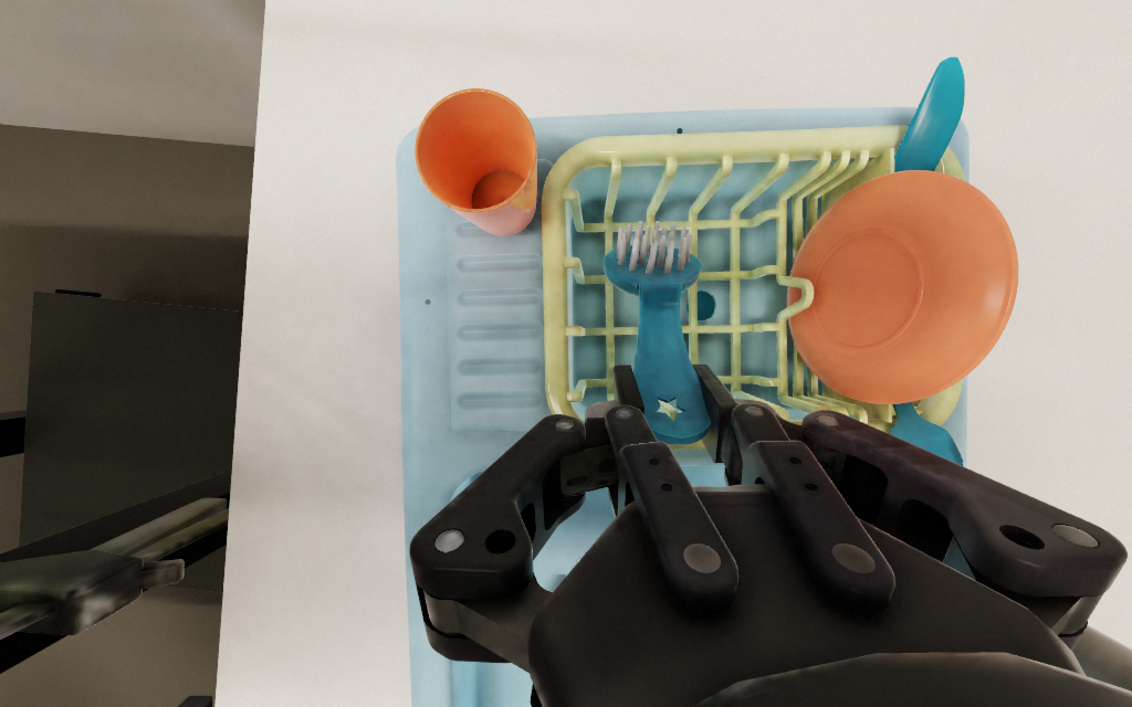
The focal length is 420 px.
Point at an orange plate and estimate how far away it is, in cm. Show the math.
Pixel: (879, 305)
Opposite edges: (900, 403), (906, 171)
Apparent span = √((906 - 900)² + (403 - 171)²) = 232 px
Real span ≈ 9.3 cm
Distance = focal length · real span / apparent span = 420 · 9.3 / 232 = 16.8 cm
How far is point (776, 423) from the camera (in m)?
0.12
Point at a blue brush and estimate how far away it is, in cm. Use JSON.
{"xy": [659, 283], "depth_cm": 16.0}
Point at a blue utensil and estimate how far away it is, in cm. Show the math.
Pixel: (940, 114)
Opposite edges: (916, 109), (956, 128)
Apparent span = √((956 - 916)² + (128 - 109)²) = 44 px
Real span ≈ 1.7 cm
Distance = focal length · real span / apparent span = 420 · 1.7 / 44 = 16.2 cm
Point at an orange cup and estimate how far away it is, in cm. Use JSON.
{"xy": [463, 154], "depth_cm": 16.8}
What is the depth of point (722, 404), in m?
0.13
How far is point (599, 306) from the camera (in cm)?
25.3
